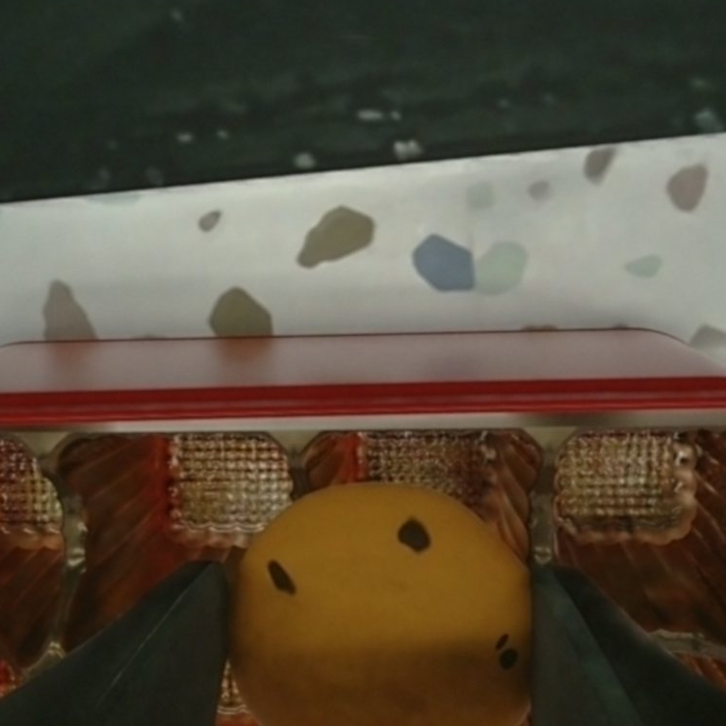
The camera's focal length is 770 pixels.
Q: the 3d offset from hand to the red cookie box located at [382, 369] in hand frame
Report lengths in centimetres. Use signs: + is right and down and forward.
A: (-0.2, -3.6, +3.5)
